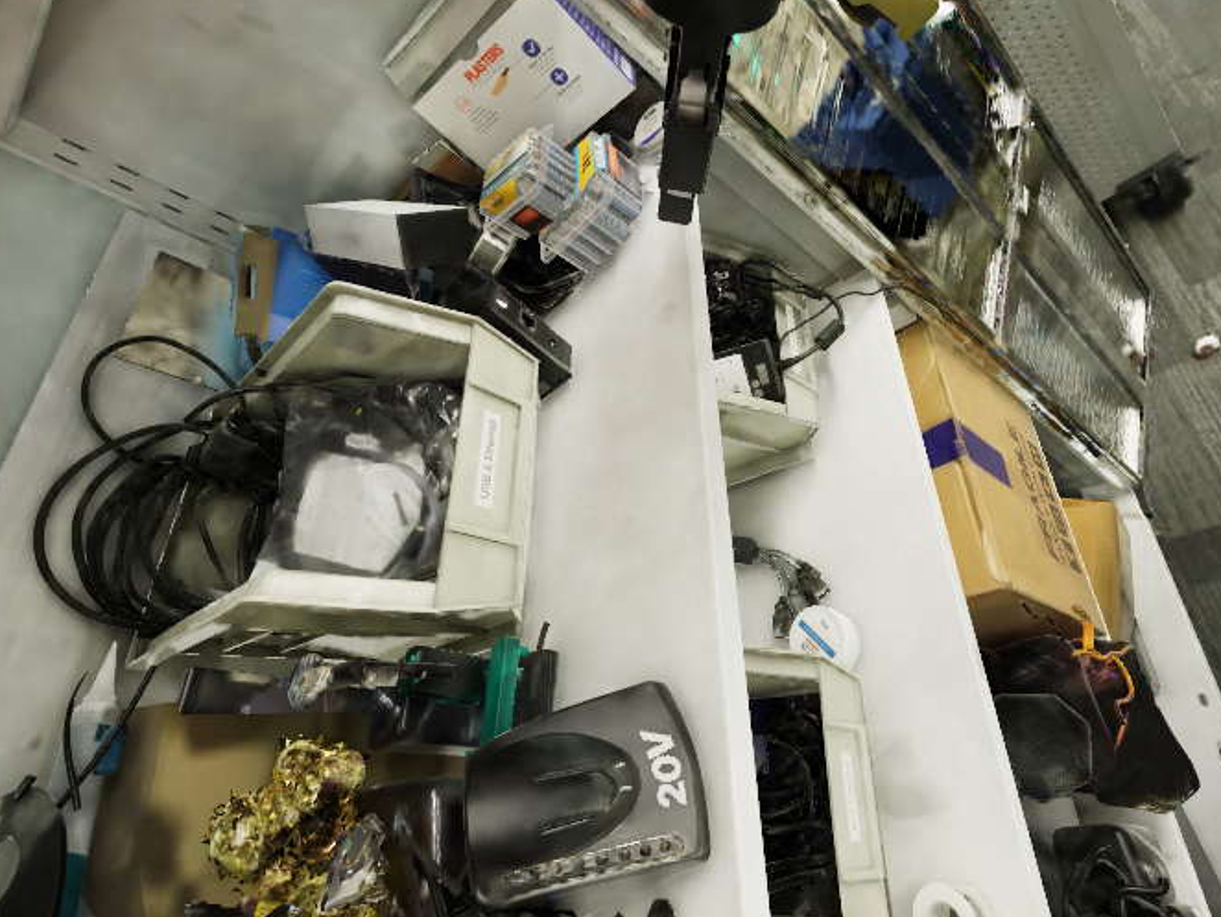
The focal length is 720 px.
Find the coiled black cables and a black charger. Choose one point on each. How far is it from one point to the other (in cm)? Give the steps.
Coiled black cables: at (253, 449), depth ≈ 56.6 cm
Black charger: at (535, 801), depth ≈ 34.9 cm
Offset in the image plane ≈ 31.2 cm
Depth offset = 56.6 - 34.9 = 21.7 cm
Straight-line distance = √(offset in the image plane² + depth offset²) = √(31.2² + 21.7²) = 38.0 cm
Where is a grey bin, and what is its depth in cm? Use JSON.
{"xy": [851, 774], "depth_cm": 56.0}
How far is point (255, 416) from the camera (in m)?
0.569
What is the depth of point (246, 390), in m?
0.512
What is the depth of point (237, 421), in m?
0.566
